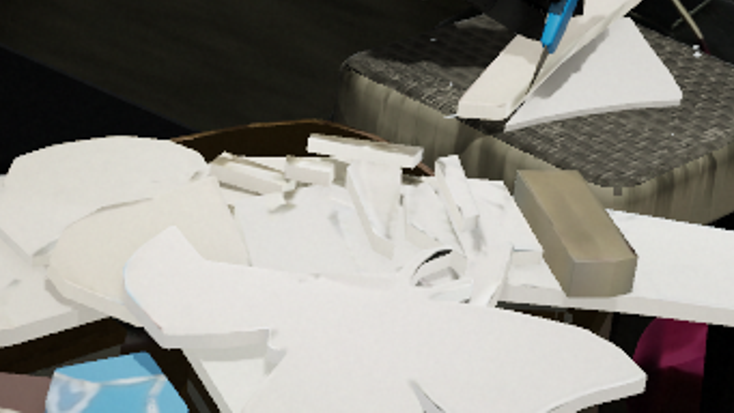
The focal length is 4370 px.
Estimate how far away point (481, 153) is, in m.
3.631
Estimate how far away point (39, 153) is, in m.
3.384
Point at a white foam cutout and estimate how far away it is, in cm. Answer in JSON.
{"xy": [349, 323], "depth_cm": 315.4}
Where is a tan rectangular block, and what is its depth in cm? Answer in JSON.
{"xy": [539, 194], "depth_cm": 342.8}
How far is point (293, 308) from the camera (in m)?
3.160
